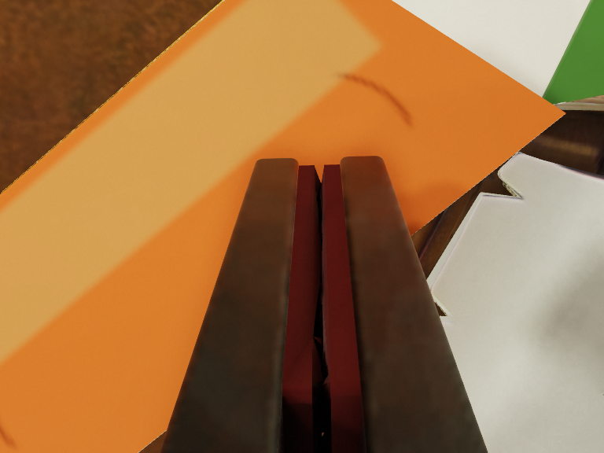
[INFO] farther of the surface at (242, 257) and the flattened white carton located at (437, 270): flattened white carton located at (437, 270)
[INFO] the surface at (499, 252) vs the surface at (410, 89) depth delta (cm): 34.8
[INFO] closer one (the surface at (102, 162), the surface at (584, 319)): surface at (102, 162)
[INFO] the surface at (12, 208) distance from viewpoint (cm): 9.2
[INFO] 3D distance between the surface at (584, 319) and the flattened white carton located at (437, 270) (cm): 11.8
